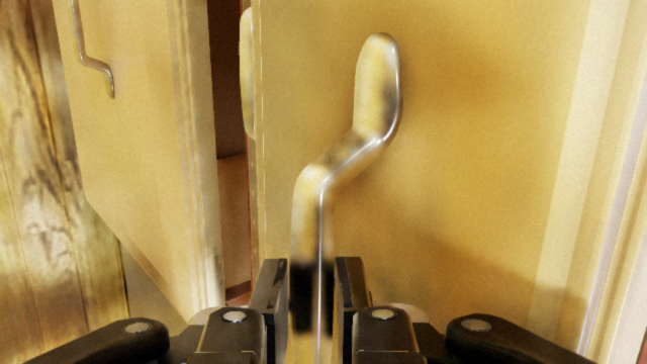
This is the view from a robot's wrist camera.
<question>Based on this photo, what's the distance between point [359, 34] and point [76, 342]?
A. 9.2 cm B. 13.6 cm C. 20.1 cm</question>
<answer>A</answer>
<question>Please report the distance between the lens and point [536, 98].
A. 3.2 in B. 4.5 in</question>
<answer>B</answer>
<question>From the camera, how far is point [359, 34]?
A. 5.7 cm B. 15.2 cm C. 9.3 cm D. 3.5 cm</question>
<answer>B</answer>
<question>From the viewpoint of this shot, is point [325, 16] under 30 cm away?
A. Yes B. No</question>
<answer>A</answer>
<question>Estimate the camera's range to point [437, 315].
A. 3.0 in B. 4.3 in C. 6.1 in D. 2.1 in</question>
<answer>C</answer>
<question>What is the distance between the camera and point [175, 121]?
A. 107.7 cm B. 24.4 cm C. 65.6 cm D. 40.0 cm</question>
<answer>D</answer>
